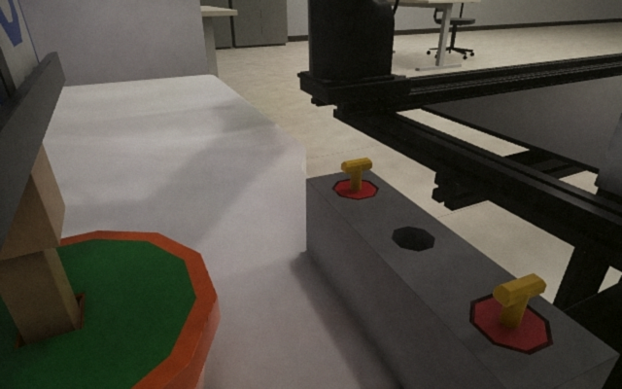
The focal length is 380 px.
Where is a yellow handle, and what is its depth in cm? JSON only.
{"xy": [498, 320], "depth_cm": 11.2}
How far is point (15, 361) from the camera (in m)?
0.097
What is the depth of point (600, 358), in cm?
10.0
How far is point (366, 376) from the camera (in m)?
0.145
